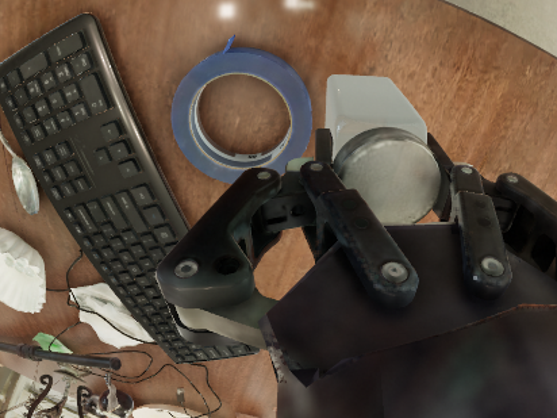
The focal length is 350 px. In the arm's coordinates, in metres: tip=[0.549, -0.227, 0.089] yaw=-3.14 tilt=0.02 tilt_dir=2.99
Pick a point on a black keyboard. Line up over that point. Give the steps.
Black keyboard: at (135, 210)
Spot straight below the gripper: (354, 105)
Offset right in the image ≈ -0.193 m
Offset up in the image ≈ -0.113 m
Image right, in the arm's axes = (cos(yaw), sin(yaw)) = (cos(-3.14), sin(-3.14)) = (-1.000, -0.002)
Image up, in the arm's axes = (-sin(yaw), cos(yaw)) = (0.002, -1.000)
Move = offset right × image right + offset up × image up = -0.193 × (-1.000, -0.002) + (-0.113) × (0.002, -1.000) = (0.193, 0.113) m
New position = tip + move = (0.549, -0.227) + (0.193, 0.113) = (0.742, -0.114) m
Length of the move = √(0.193² + 0.113²) = 0.224 m
Lined up before the move (within 0.02 m)? 0.224 ≥ 0.02, so no
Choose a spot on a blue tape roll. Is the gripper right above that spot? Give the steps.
Blue tape roll: at (249, 65)
Spot straight below the gripper: (354, 105)
Offset right in the image ≈ -0.073 m
Offset up in the image ≈ 0.021 m
Image right, in the arm's axes = (cos(yaw), sin(yaw)) = (cos(-3.14), sin(-3.14)) = (-1.000, -0.002)
Image up, in the arm's axes = (-sin(yaw), cos(yaw)) = (0.002, -1.000)
Move = offset right × image right + offset up × image up = -0.073 × (-1.000, -0.002) + 0.021 × (0.002, -1.000) = (0.073, -0.021) m
New position = tip + move = (0.549, -0.227) + (0.073, -0.021) = (0.622, -0.248) m
Length of the move = √(0.073² + (-0.021)²) = 0.076 m
Lined up (within 0.02 m)? 0.076 ≥ 0.02, so no
